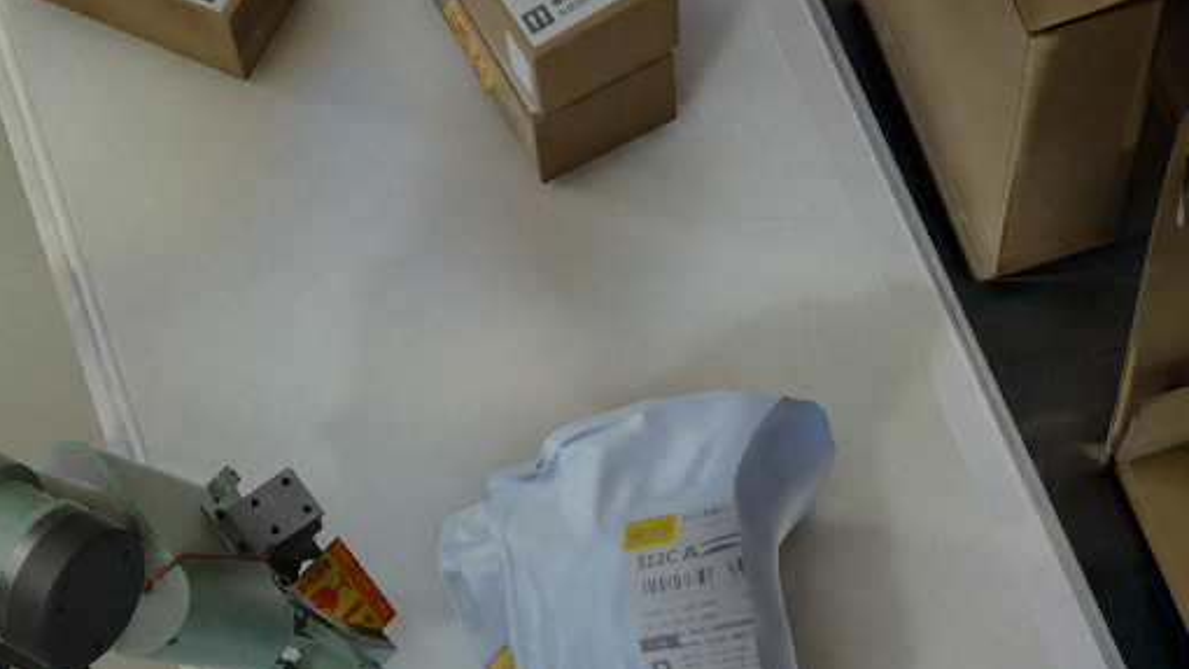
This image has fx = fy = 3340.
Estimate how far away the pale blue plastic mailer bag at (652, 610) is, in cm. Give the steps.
Real size ≈ 15.4 cm
Opposite edges: (455, 610), (785, 610)
Size in pixels = 785 − 455 = 330 px
Depth = focal length × real size ÷ size in pixels = 3340 × 15.4 ÷ 330 = 155.9 cm
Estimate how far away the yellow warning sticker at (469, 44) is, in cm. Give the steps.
Real size ≈ 5.0 cm
Opposite edges: (447, 0), (491, 88)
Size in pixels = √((491 − 447)² + (88 − 0)²) = 98 px
Depth = focal length × real size ÷ size in pixels = 3340 × 5.0 ÷ 98 = 170.4 cm
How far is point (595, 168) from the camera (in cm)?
167.3
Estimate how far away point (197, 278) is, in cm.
166.7
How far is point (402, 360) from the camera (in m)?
1.639
